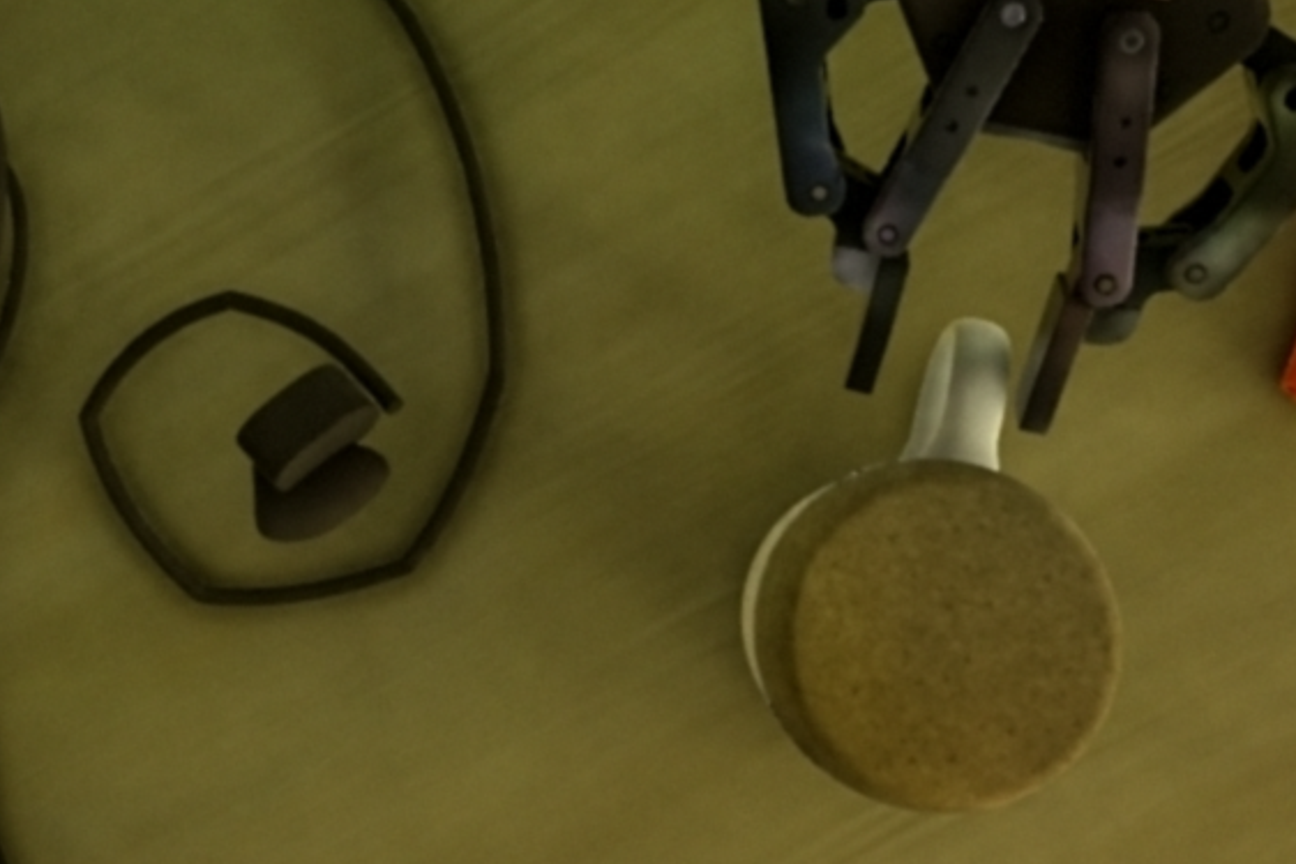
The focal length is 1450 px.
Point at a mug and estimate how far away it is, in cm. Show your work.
Position in the image: (886, 662)
Edge pixels: (749, 659), (1074, 523)
Size in pixels = √((1074 − 749)² + (659 − 523)²) = 352 px
True size ≈ 8.2 cm
Depth = focal length × true size / size in pixels = 1450 × 8.2 / 352 = 33.8 cm
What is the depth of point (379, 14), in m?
0.48
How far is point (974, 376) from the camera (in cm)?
36.6
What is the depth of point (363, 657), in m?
0.46
